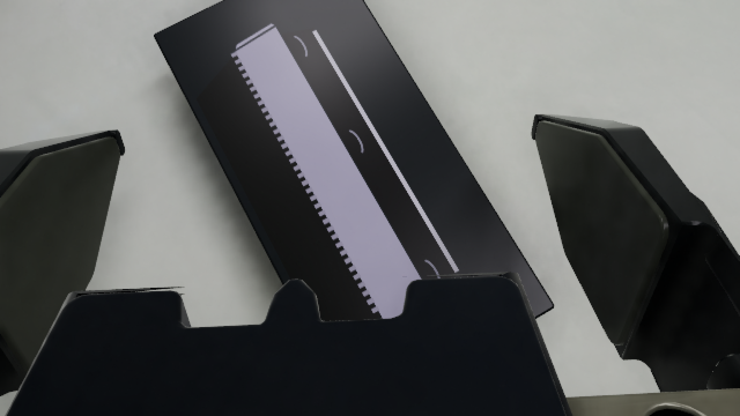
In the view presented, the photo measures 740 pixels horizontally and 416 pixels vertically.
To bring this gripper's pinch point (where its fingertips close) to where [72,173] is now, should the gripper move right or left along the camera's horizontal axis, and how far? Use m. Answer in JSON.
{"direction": "left", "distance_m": 0.045}

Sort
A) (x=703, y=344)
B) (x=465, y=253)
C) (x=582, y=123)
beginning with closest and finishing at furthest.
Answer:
(x=703, y=344), (x=582, y=123), (x=465, y=253)

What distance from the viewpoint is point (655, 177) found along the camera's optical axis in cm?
8.0

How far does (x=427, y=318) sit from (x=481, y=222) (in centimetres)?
9.8

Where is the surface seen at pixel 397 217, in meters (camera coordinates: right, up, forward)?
(0.007, -0.002, 0.132)

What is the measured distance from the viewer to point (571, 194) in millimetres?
103

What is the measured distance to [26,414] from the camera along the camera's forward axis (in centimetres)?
3.2

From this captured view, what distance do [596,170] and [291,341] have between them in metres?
0.073

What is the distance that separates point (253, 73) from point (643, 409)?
0.121 meters

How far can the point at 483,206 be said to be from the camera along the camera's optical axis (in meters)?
0.133

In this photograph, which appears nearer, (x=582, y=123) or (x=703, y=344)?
(x=703, y=344)

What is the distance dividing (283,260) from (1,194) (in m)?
0.062

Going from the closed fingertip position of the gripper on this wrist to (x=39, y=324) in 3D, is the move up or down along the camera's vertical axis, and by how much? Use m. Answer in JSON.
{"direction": "down", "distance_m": 0.035}

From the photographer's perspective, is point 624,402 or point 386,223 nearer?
point 624,402

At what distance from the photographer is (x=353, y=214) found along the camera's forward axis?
133mm

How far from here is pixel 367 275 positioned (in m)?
0.129

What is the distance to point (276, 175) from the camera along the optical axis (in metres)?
0.135

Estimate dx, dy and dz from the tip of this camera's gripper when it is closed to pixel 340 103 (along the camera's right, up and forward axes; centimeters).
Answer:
(0.1, 1.0, 1.8)

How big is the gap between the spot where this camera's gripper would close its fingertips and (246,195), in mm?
29

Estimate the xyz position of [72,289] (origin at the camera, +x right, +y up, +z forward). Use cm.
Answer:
(-5.3, -1.4, 9.7)

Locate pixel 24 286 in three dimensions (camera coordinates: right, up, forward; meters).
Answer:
(-0.053, -0.012, 0.083)

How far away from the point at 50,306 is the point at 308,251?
0.184ft

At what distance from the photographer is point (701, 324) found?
0.241 ft

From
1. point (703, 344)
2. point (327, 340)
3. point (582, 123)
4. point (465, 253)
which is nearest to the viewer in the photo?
point (327, 340)

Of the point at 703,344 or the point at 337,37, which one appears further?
the point at 337,37

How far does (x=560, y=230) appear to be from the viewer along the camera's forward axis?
0.358ft
